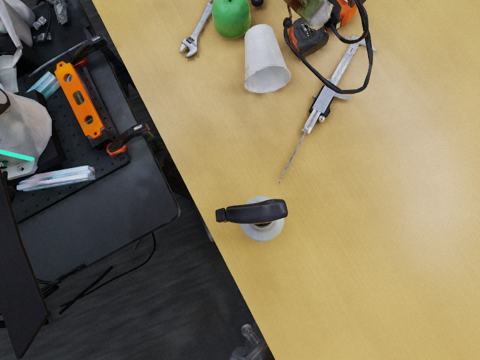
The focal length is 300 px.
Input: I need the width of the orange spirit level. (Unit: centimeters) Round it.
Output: 5 cm
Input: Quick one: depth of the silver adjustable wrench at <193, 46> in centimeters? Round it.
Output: 64 cm
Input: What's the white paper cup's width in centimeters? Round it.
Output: 7 cm
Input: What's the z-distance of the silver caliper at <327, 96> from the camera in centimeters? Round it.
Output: 59 cm
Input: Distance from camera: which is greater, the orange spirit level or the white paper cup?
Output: the orange spirit level
